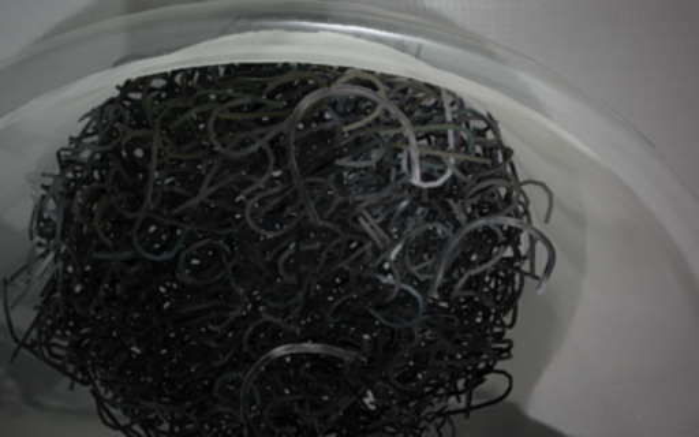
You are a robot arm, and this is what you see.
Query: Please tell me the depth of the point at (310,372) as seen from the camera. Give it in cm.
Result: 11.6 cm
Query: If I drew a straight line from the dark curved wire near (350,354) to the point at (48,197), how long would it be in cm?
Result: 4.4 cm
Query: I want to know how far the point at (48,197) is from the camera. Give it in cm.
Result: 10.1 cm
